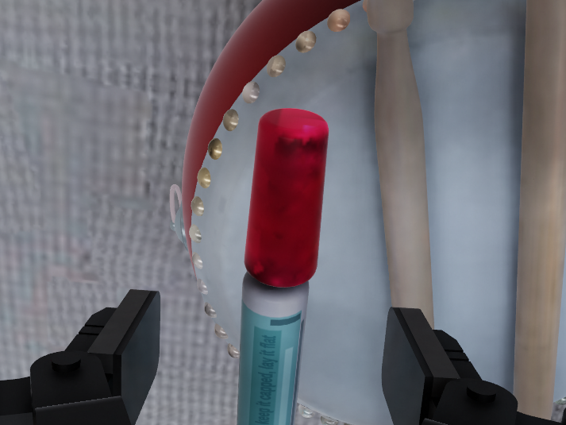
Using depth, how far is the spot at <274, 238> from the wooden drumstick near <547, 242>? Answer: Looks like 122 mm.
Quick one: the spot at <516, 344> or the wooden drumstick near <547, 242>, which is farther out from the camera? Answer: The spot at <516, 344>.
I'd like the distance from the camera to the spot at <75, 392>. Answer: The spot at <75, 392> sits about 102 mm away.
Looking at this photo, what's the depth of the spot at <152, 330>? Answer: Around 146 mm.
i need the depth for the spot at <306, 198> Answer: It's about 139 mm away.
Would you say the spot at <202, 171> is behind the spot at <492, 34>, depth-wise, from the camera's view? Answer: yes
